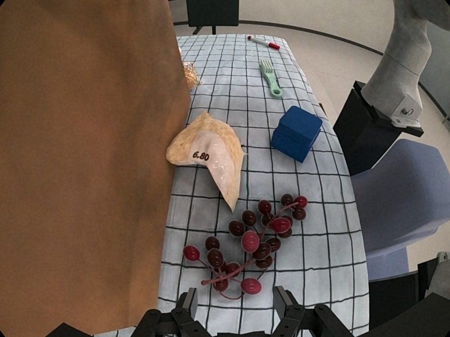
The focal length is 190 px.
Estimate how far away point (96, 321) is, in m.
0.082
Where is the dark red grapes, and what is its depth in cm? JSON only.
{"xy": [284, 231], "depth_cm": 20.1}
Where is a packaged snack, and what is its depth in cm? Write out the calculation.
Position in the image: (190, 142)
Endpoints: (182, 130), (240, 176)
Size in pixels = sqrt((240 - 182)^2 + (176 - 130)^2) = 74 px
Physical size: about 10.8 cm
Depth = focal length * physical size / size in pixels = 190 * 10.8 / 74 = 27.7 cm
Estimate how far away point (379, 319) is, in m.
0.204
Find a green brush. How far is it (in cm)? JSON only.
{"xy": [267, 74], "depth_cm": 42.7}
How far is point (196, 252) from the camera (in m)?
0.198
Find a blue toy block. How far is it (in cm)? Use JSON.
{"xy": [301, 133], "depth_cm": 25.2}
